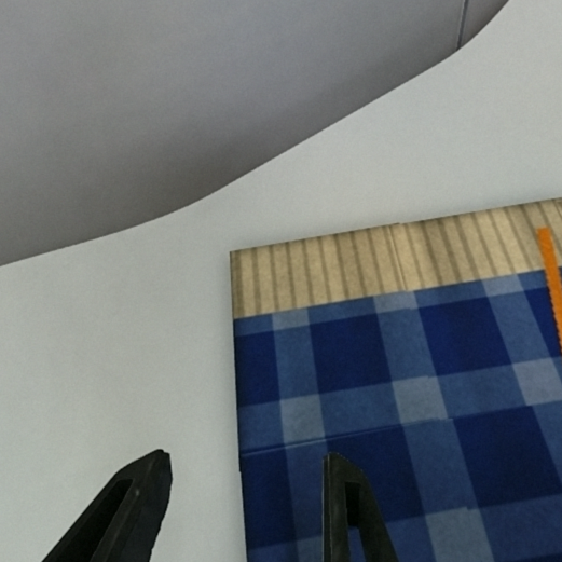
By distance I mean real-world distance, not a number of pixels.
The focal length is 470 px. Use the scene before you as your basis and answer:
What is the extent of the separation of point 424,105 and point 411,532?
18.7 centimetres

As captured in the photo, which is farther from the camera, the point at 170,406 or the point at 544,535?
the point at 170,406

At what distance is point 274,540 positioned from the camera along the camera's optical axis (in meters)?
0.151

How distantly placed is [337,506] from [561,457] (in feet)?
0.314

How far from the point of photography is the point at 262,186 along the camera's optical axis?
0.220m

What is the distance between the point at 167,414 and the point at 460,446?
0.336 feet

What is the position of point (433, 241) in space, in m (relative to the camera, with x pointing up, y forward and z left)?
(0.017, 0.187, -0.062)

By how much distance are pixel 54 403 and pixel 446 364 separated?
0.146 meters

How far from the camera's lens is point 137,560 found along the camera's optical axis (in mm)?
92

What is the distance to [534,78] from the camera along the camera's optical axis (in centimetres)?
22.3

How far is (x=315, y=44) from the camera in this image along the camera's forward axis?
27.1cm

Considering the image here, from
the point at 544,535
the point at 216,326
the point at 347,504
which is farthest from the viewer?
the point at 216,326

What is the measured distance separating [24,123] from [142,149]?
6.1cm

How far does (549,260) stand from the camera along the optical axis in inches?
6.87

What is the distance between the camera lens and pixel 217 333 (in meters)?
0.190

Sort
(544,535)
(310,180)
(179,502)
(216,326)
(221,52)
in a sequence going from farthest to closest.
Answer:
(221,52), (310,180), (216,326), (179,502), (544,535)

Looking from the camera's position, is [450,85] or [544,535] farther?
[450,85]

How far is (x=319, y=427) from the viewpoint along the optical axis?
163mm

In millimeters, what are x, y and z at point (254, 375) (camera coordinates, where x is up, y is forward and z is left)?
(-34, 175, 9)

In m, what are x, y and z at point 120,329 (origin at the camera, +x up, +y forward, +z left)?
(-0.019, 0.199, 0.065)

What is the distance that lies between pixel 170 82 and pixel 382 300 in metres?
0.166

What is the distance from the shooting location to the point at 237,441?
0.551ft
